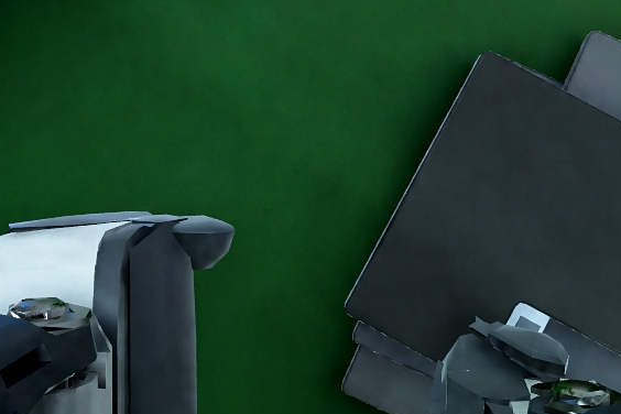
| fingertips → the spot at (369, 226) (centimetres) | 5.2 |
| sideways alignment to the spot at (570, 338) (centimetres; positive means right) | +5.1 |
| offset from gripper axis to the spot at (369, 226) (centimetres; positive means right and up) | (+1.0, +2.0) |
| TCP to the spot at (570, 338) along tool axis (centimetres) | 3.3 |
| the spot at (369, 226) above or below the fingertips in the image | above |
